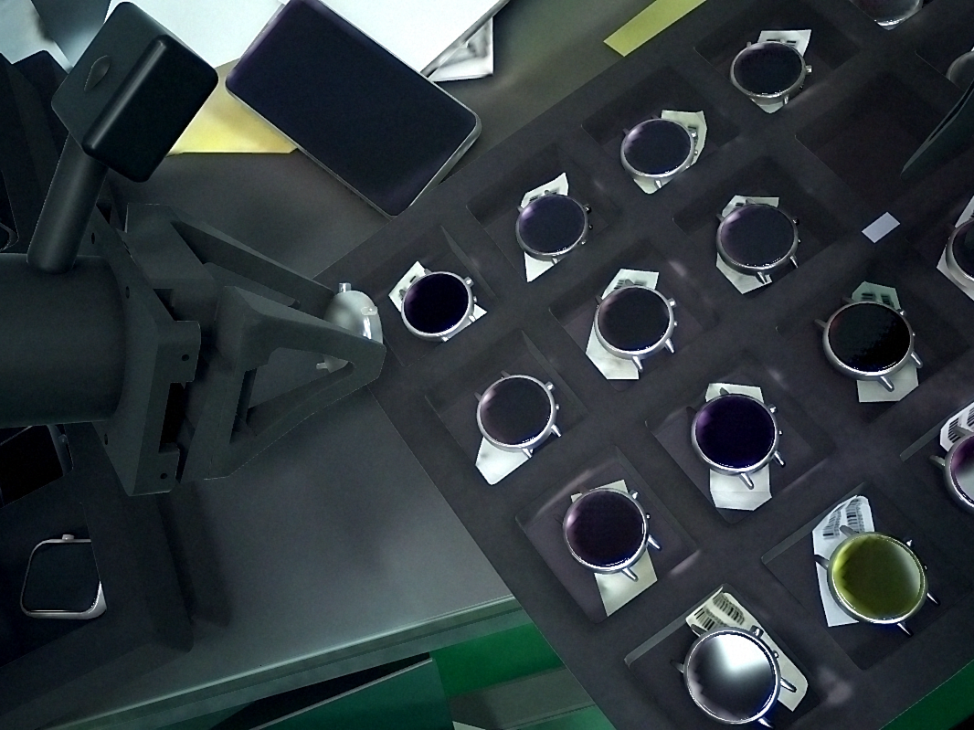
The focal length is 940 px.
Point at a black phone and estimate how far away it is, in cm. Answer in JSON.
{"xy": [385, 136], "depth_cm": 55.8}
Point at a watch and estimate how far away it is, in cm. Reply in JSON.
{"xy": [652, 163], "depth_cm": 50.6}
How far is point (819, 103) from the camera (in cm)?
47.7
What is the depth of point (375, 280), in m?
0.505
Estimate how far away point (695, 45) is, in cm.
51.1
